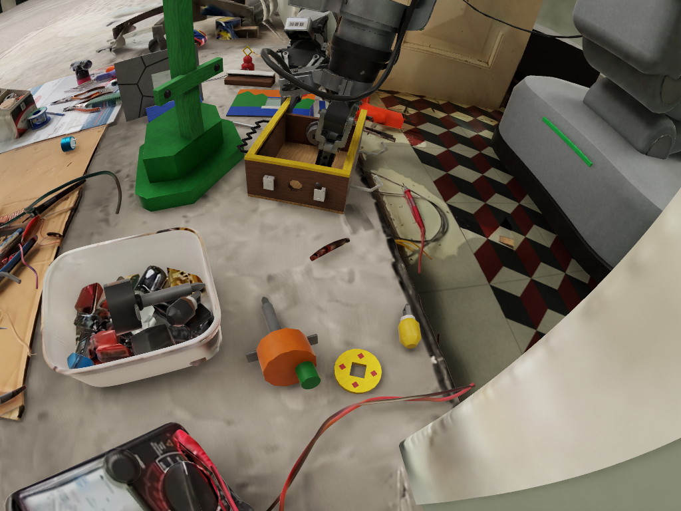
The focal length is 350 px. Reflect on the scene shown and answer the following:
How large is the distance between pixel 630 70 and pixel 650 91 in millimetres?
51

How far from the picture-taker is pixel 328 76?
351 millimetres

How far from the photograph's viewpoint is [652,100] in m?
0.39

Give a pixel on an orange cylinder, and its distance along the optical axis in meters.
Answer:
(290, 350), 0.269 meters

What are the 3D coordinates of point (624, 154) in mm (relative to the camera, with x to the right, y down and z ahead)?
(513, -184, 475)

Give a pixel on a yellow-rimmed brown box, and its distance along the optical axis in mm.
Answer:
(274, 168), 412 mm

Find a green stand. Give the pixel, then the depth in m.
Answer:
[191,132], 0.413 m

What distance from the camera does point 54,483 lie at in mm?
119

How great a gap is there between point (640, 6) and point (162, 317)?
2.496 ft

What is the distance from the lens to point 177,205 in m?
0.43

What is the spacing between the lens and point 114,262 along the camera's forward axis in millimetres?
307

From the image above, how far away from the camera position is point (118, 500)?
0.468 ft

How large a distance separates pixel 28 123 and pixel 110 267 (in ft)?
1.97

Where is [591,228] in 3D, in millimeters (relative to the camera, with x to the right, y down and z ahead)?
(462, -50, 534)

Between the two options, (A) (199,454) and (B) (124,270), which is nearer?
(A) (199,454)

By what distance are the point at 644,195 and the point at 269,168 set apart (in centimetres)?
59.3

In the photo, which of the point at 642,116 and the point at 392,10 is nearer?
the point at 392,10

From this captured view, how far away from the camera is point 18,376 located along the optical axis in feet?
0.80

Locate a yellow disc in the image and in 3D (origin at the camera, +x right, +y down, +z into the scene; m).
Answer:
[372,380], at (0.029, 0.114, 0.307)

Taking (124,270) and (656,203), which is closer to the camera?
(124,270)

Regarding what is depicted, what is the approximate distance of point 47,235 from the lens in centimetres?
35.9
